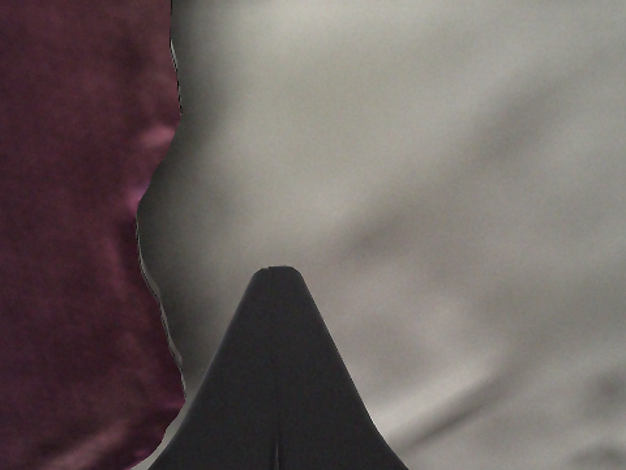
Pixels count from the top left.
Query: The surface at (151, 419) vs the surface at (511, 41): how much deeper into the scene is the first (inches)? Answer in a sentence.
Result: That's about 0.9 inches.
Query: Estimate the camera's range to the surface at (47, 264). Give it in inches. Tell me briefly.
Result: Somewhere near 4.7 inches.
Query: Ranking the surface at (363, 379) and the surface at (104, 13) by distance from the camera, which comes out farther? Answer in a sentence.
Result: The more distant is the surface at (363, 379).
Query: Is the surface at (518, 68) nearer the camera than the surface at (234, 400), or is it the reverse? Answer in a sentence.
Result: I'd say the surface at (234, 400).
Query: Could you work out the distance between the surface at (511, 41) and the surface at (234, 400) (inches)? Tell me briefly.
Result: Around 2.4 inches.
